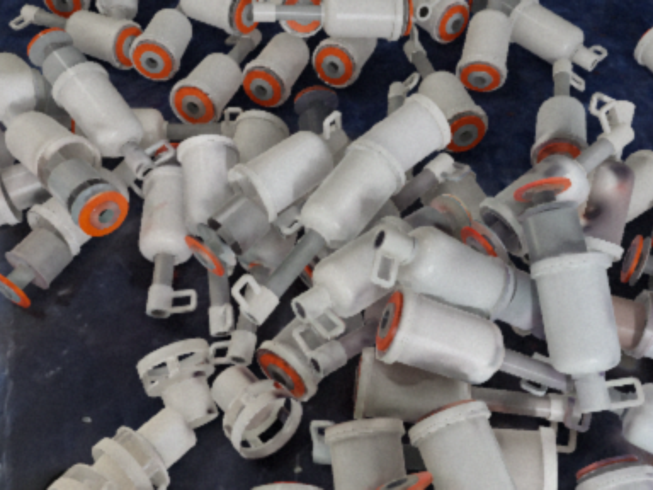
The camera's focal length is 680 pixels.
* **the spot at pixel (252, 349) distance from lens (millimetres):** 804
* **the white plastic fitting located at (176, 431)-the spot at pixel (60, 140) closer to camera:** white plastic fitting located at (176, 431)
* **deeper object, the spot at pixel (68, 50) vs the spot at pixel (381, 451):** spot at pixel (68, 50)
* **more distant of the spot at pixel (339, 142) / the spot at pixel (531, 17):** spot at pixel (531, 17)
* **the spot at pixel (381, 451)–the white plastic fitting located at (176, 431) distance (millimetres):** 222
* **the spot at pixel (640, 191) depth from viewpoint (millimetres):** 906
